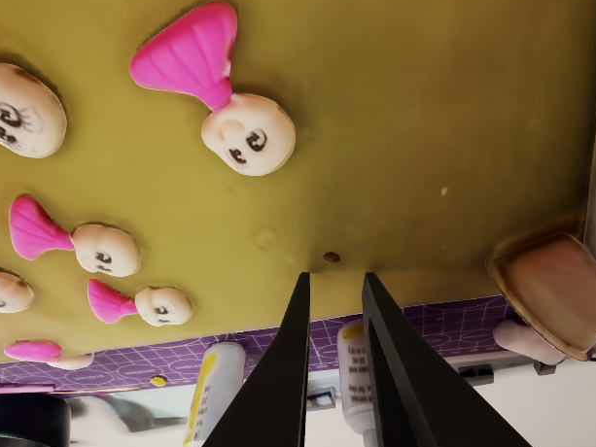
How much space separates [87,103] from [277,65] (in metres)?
0.050

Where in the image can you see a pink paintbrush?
[21, 387]

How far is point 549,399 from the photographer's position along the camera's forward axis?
257 mm

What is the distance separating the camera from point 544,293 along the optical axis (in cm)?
10.4

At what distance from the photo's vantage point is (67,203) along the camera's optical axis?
0.364 feet

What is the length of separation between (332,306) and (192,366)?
117 millimetres

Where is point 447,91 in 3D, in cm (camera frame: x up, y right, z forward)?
(3.3, 3.7, 8.4)

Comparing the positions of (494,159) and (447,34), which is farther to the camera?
(494,159)

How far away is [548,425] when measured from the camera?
29.7cm

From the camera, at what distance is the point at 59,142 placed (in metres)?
0.094

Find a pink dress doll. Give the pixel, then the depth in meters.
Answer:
(4, 119), 0.084 meters

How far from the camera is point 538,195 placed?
0.346 feet

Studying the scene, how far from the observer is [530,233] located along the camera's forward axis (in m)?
0.117

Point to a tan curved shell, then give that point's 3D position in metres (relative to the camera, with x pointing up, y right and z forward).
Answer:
(549, 268), at (-0.014, 0.079, 0.105)

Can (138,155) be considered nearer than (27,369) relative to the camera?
Yes

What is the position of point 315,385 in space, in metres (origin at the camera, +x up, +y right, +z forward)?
(-0.112, 0.013, 0.239)

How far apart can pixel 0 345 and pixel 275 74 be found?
193 millimetres

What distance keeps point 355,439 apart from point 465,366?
0.545 feet

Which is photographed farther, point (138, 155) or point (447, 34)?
point (138, 155)

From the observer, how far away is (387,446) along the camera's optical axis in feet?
0.325
